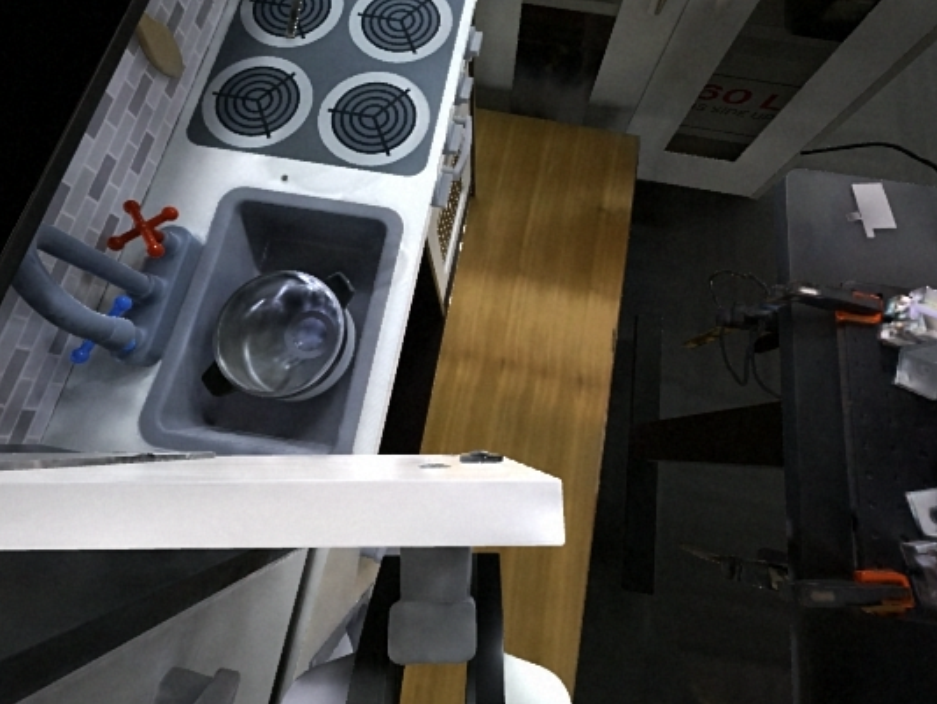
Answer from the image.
<question>To line the hand up with the orange cross-shaped tap handle at pixel (167, 215), how far left or right, and how far up or down, in mm?</question>
<answer>Just 252 mm left and 81 mm up.</answer>
<question>In which direction and by how much should the end effector translate sideways to align with the grey pot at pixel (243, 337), in mm?</question>
<answer>Estimate: 233 mm left.</answer>
<question>Shift the hand to face the faucet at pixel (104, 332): how much over and up or down, in mm?</question>
<answer>The move is 232 mm left and 9 mm up.</answer>
<question>How far does the arm still need to advance before the fingertips are even with the orange cross-shaped tap handle at pixel (167, 215), in mm?</question>
<answer>309 mm along the approach axis.</answer>
<question>find the forward offset of the grey pot from the fingertips along the approach axis
Measure in mm.</question>
<answer>377 mm in the pointing direction.</answer>
